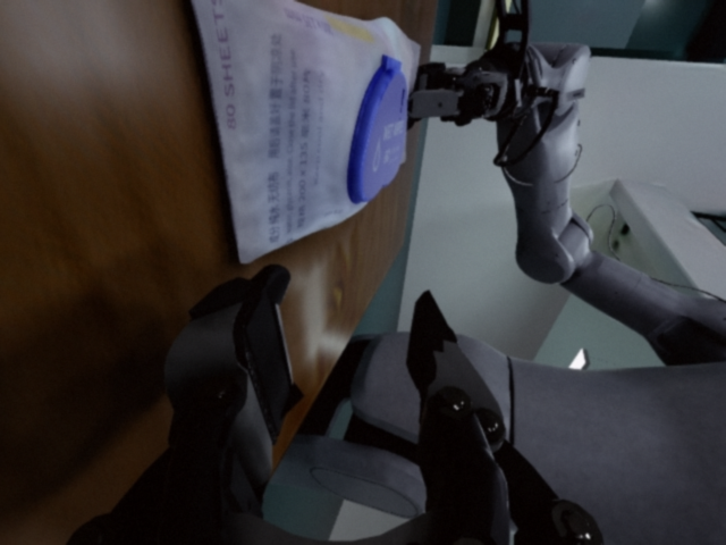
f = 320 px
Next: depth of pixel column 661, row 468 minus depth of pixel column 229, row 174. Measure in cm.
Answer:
19.1 cm
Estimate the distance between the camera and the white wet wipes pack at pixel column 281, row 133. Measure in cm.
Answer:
13.3 cm
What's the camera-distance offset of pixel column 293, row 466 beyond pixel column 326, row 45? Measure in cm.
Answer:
34.9 cm
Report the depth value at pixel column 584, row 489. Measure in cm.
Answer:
32.7 cm
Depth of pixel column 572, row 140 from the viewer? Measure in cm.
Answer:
45.2 cm
